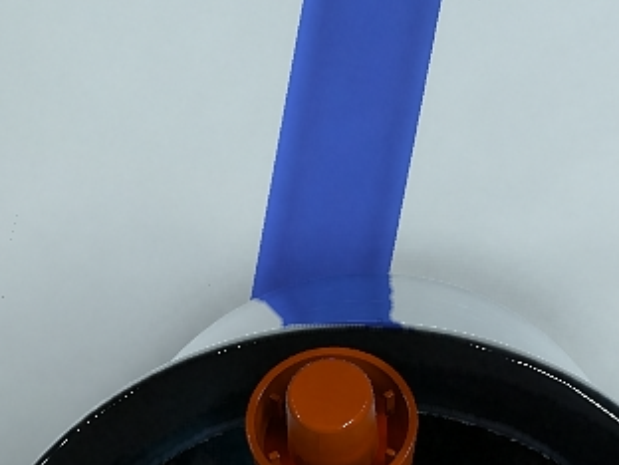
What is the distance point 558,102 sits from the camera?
0.822 feet

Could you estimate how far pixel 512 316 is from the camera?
0.235 metres

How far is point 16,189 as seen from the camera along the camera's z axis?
258mm

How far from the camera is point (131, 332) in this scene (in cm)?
25.9

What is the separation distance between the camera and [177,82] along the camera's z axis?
0.835 ft

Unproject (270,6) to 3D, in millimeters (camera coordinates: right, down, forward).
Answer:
(-7, -39, 253)

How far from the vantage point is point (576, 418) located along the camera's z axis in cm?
16.3

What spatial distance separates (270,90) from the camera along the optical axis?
0.832ft

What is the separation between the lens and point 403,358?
6.42 inches

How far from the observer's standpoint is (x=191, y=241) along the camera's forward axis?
0.843 feet
